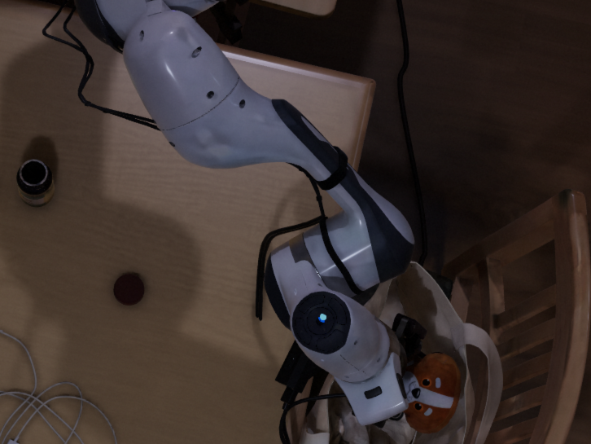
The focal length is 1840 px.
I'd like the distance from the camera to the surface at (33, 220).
~8.0 ft

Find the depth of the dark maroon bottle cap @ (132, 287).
~7.9 ft

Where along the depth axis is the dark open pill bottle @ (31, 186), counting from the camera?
~7.8 ft

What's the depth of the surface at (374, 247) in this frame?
~7.0 ft

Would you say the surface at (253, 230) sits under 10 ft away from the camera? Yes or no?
yes

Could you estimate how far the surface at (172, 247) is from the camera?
~8.0 ft

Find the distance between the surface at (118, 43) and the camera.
~7.0 ft

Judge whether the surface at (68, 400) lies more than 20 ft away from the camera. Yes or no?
no

